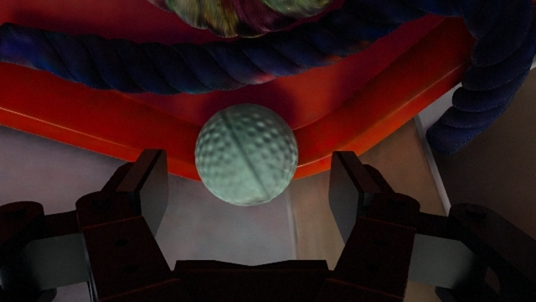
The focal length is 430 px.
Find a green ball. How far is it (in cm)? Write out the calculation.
Pixel: (247, 153)
Opposite edges: (246, 103), (246, 206)
Span in the image = 206 − 103 = 103 px
Actual span ≈ 3.8 cm
Depth = focal length × actual span / span in the image = 430 × 3.8 / 103 = 15.9 cm
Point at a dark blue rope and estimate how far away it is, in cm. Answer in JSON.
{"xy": [108, 67], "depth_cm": 13.3}
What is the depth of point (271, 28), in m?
0.12
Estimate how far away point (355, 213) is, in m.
0.12
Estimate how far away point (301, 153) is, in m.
0.19
